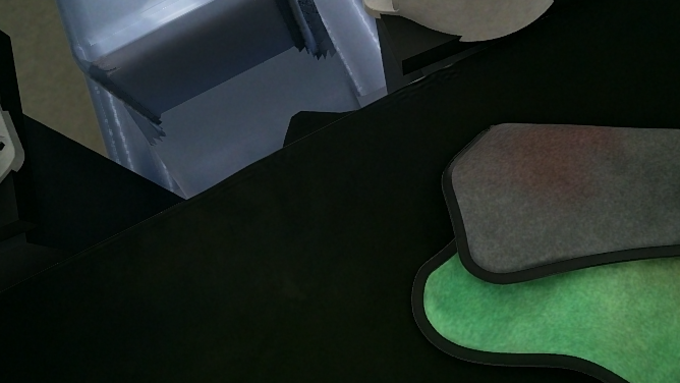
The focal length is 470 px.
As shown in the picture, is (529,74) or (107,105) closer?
(529,74)

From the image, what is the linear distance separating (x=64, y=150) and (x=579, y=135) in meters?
0.49

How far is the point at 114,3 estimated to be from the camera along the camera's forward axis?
41.5cm

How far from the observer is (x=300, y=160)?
377mm

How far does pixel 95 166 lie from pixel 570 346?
20.35 inches

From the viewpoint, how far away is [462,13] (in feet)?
1.12

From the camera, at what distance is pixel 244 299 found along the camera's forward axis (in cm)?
35.4

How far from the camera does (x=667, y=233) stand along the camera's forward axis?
0.973ft

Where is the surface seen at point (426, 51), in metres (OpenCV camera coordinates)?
(0.066, -0.107, 0.362)

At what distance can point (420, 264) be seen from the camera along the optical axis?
0.34 metres

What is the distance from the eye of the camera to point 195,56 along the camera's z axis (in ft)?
1.48

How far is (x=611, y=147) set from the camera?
31.6cm

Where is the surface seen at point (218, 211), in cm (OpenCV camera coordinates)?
(-9.7, 1.6, 37.7)

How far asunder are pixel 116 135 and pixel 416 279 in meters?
0.67

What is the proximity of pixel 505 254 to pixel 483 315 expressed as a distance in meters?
0.04

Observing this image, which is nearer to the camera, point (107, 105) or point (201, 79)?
point (201, 79)

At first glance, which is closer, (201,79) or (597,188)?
(597,188)
